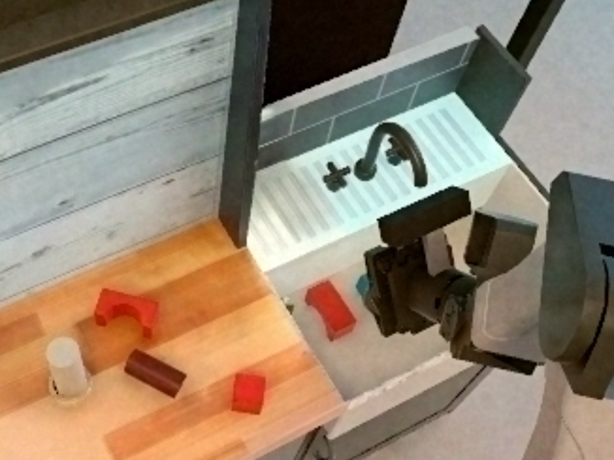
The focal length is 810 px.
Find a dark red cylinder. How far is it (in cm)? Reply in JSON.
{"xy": [136, 368], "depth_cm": 77.2}
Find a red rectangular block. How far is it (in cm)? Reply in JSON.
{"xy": [334, 302], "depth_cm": 91.5}
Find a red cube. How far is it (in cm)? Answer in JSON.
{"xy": [245, 394], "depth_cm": 75.7}
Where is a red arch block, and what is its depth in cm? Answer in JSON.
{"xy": [121, 306], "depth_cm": 80.5}
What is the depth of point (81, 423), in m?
0.768
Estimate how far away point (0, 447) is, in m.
0.752
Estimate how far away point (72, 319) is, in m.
0.820
